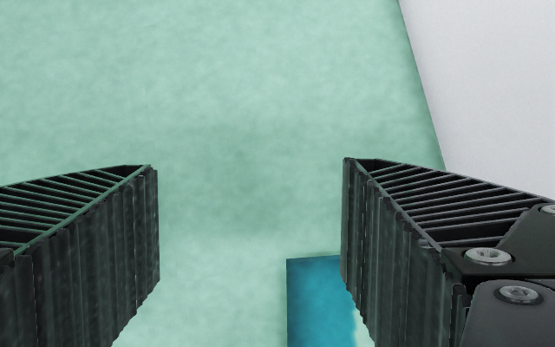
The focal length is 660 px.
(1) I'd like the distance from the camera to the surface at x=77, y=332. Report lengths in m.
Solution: ~0.096 m
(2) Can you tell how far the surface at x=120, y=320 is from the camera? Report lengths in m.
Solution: ~0.117 m
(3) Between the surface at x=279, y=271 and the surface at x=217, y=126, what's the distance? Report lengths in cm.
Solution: ~4.2 cm
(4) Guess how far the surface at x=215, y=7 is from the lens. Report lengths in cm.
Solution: ~18.4 cm
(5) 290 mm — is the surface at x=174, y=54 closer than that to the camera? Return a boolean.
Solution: True
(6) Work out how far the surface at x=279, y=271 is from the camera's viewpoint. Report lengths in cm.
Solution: ~16.9 cm
